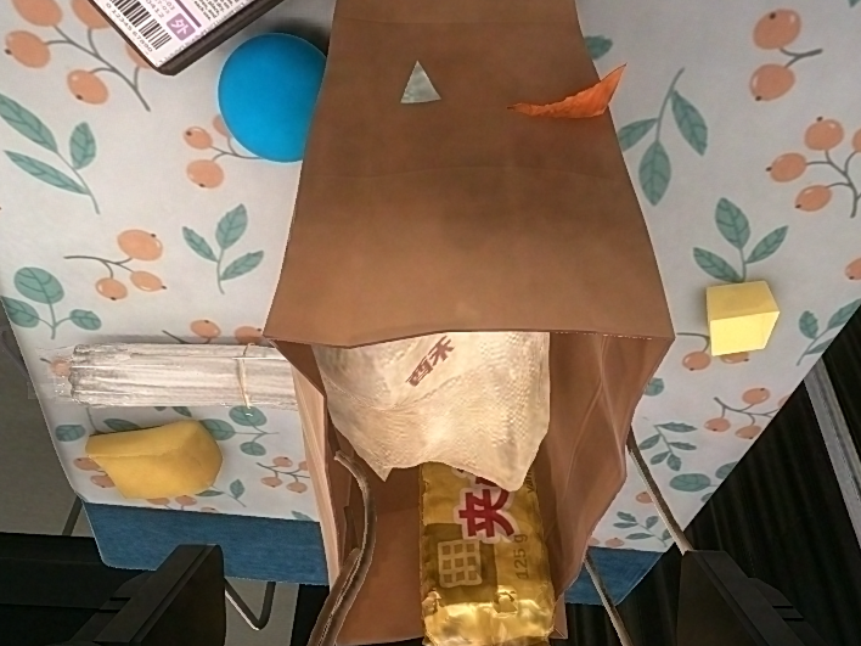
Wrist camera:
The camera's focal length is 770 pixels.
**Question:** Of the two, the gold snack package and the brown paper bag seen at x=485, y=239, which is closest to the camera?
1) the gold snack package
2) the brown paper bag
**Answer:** 2

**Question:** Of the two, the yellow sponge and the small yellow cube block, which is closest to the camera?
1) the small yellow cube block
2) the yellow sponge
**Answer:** 1

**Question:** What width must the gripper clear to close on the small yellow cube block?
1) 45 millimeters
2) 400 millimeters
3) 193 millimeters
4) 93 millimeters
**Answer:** 1

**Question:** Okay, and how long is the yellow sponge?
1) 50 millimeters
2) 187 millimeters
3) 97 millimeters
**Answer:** 3

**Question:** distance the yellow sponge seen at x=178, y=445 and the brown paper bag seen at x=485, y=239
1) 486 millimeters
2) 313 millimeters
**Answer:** 1

